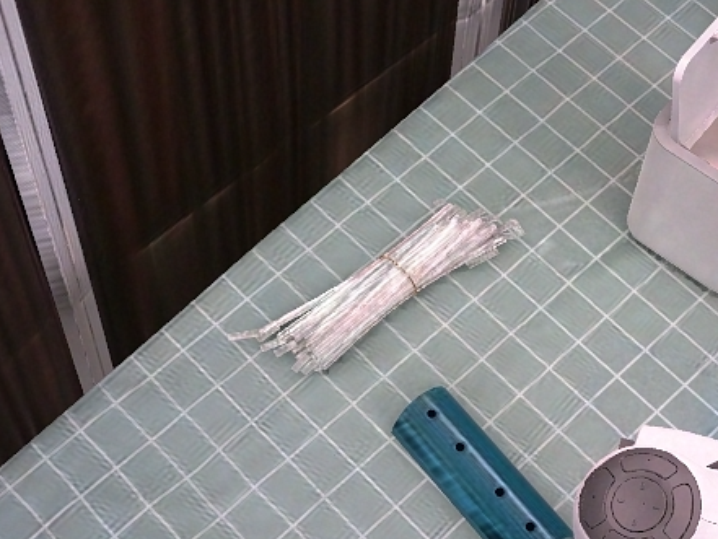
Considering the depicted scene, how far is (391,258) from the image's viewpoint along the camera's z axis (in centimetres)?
135.4

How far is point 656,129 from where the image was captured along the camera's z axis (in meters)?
1.263

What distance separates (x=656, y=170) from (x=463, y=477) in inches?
12.49

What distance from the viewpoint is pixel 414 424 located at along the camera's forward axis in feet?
4.170

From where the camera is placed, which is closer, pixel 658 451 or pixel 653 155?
pixel 658 451

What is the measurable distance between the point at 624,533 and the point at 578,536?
0.034m

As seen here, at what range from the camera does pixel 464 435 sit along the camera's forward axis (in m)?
1.262

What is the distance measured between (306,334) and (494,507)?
228mm

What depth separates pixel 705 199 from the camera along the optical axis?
4.161 feet

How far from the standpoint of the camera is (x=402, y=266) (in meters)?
1.344

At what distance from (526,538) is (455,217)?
31.4 cm

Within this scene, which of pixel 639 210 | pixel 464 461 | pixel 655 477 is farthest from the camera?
pixel 639 210

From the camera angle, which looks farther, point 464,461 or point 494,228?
point 494,228

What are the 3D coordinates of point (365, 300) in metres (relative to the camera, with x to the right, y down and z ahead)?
(0.006, 0.028, 1.323)

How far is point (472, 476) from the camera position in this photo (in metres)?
1.244

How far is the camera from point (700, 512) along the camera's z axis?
2.675 feet

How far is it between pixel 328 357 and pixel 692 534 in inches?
21.38

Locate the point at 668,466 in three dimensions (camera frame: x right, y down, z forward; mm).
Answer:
(174, 111, 829)

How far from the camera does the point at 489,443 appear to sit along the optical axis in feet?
4.149

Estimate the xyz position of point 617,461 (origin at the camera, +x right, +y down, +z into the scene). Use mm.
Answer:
(148, 110, 844)

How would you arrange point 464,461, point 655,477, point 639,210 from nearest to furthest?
point 655,477 < point 464,461 < point 639,210

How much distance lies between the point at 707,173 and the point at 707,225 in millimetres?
69

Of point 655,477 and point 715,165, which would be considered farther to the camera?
point 715,165
